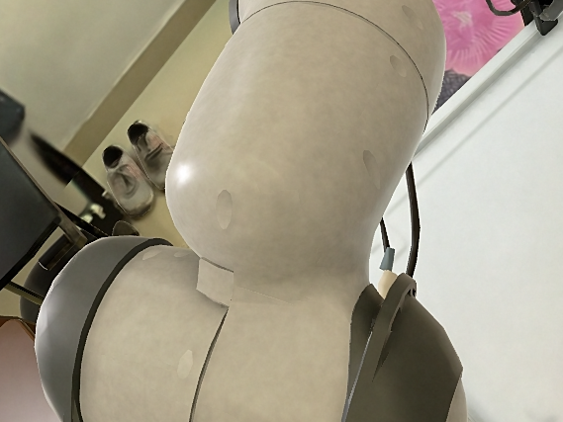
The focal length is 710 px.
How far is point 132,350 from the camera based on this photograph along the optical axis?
0.322 metres

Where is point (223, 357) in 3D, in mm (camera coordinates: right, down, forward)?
(-26, 64, 311)

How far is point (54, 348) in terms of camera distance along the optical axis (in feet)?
1.110

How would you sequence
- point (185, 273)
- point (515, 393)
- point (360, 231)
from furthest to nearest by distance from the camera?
point (515, 393), point (185, 273), point (360, 231)

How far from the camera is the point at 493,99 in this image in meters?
0.759

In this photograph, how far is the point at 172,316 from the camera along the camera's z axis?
1.058 ft

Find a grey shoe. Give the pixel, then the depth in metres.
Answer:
(155, 149), 2.195 metres

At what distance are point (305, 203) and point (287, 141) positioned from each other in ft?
0.085

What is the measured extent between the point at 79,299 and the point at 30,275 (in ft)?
6.063

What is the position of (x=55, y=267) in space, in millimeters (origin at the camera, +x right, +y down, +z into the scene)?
(-645, 161, 2007)

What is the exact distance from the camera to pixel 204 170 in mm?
292

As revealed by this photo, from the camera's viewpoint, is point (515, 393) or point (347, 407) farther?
point (515, 393)

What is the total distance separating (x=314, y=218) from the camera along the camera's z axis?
0.949 feet

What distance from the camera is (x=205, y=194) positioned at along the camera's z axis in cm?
29.3

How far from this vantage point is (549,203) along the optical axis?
67.8 centimetres

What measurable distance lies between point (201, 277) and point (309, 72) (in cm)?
10.3

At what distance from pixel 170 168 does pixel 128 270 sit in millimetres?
65

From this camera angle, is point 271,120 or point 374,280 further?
point 374,280
